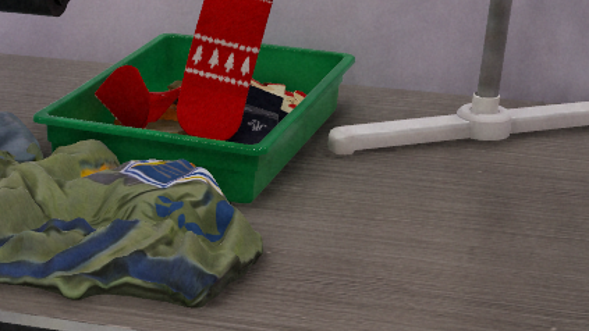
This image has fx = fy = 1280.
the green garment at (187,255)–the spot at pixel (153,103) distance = 0.38 m
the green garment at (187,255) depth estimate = 1.04 m
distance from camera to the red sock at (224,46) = 1.27 m
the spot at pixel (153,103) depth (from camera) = 1.38 m
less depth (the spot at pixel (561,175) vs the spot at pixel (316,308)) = the spot at pixel (316,308)
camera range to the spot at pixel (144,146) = 1.24 m
